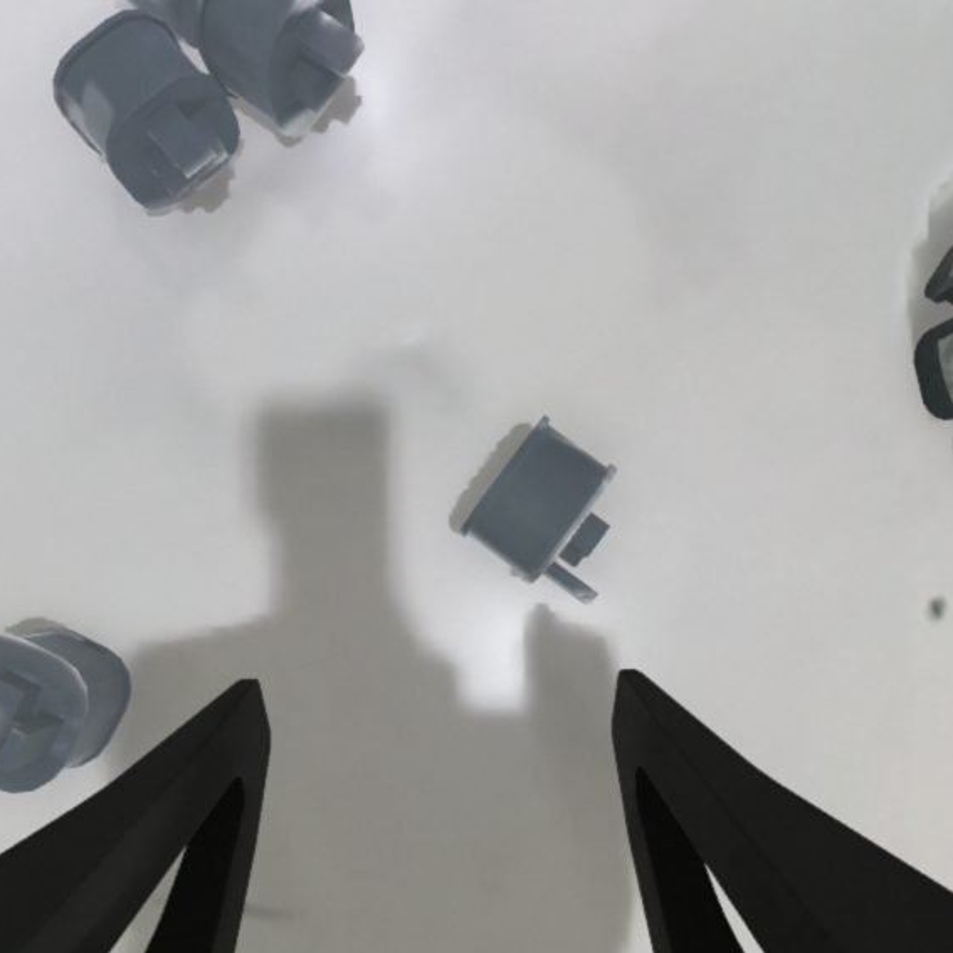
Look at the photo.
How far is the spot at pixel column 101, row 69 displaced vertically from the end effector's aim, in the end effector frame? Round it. 9 centimeters up.
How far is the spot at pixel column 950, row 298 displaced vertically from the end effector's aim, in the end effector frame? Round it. 4 centimeters up.
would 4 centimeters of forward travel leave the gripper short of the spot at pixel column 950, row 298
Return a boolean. True
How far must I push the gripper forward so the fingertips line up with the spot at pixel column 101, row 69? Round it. 9 centimeters.
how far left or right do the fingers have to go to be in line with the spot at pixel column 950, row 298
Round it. 12 centimeters right.
